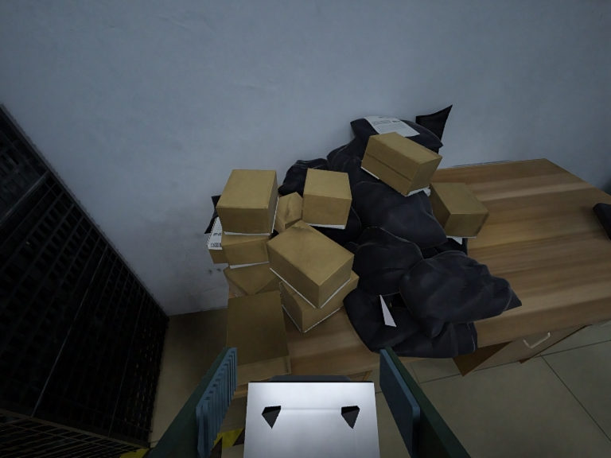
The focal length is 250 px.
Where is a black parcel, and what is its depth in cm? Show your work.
Location: (468, 289)
Opposite edges: (406, 305), (493, 275)
Size in pixels = √((493 - 406)² + (305 - 275)²) = 92 px
Actual size ≈ 16.5 cm
Depth = focal length · actual size / size in pixels = 250 · 16.5 / 92 = 44.8 cm
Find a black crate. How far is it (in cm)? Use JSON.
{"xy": [64, 426], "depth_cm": 58.7}
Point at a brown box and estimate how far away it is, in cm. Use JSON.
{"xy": [240, 195], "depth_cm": 45.4}
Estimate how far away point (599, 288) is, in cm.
55.2
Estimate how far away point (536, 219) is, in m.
0.716
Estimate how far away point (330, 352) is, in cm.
45.5
